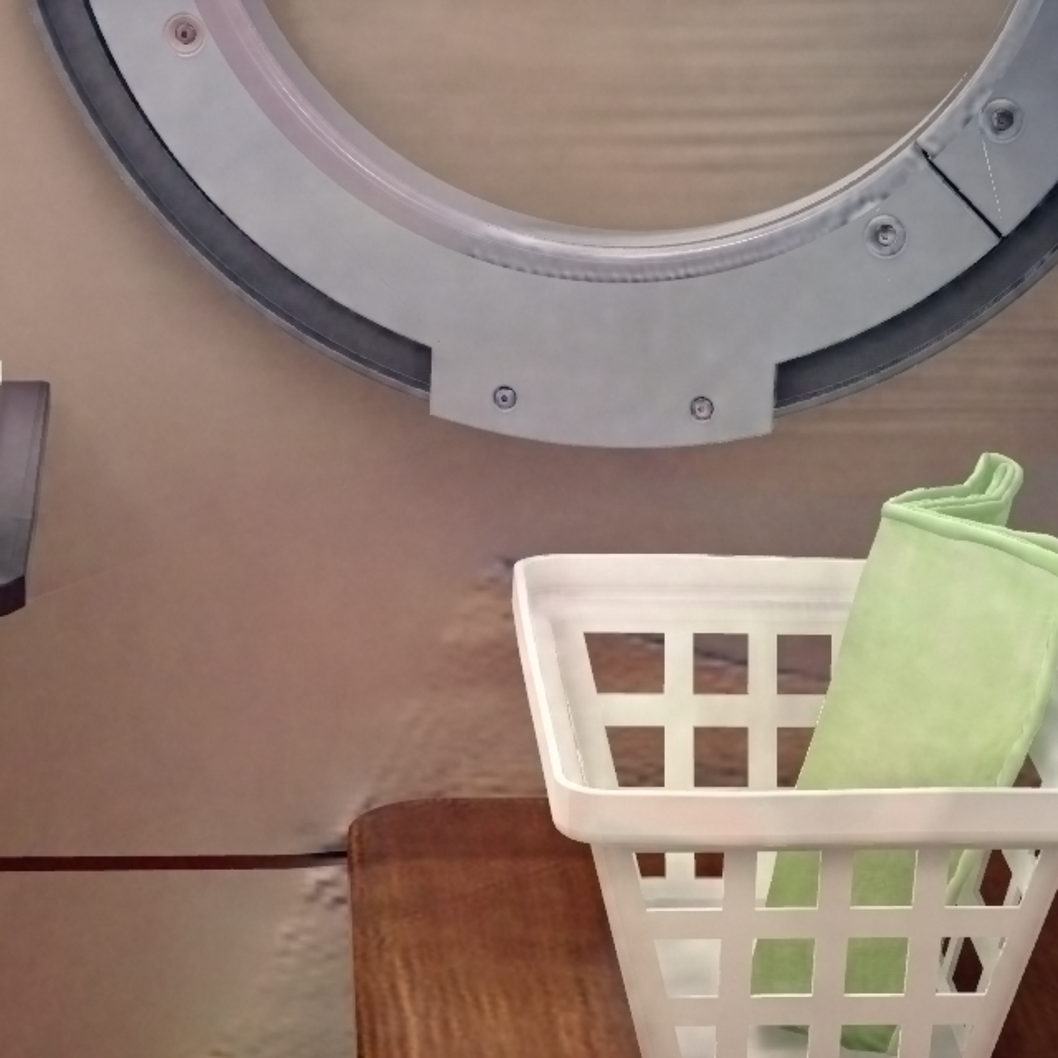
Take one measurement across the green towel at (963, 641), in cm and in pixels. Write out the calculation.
Real size ≈ 3.8 cm
Edges: (851, 607), (1056, 670)
Size in the image = sqrt((1056 - 851)^2 + (670 - 607)^2) = 214 px
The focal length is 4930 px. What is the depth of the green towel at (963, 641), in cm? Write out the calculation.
Distance = focal length * real size / size in the image = 4930 * 3.8 / 214 = 87.5 cm
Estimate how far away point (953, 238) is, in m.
0.953
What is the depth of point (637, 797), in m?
0.842
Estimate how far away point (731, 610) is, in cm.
98.0
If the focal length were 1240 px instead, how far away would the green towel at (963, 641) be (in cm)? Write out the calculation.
Distance = focal length * real size / size in the image = 1240 * 3.8 / 214 = 22.0 cm
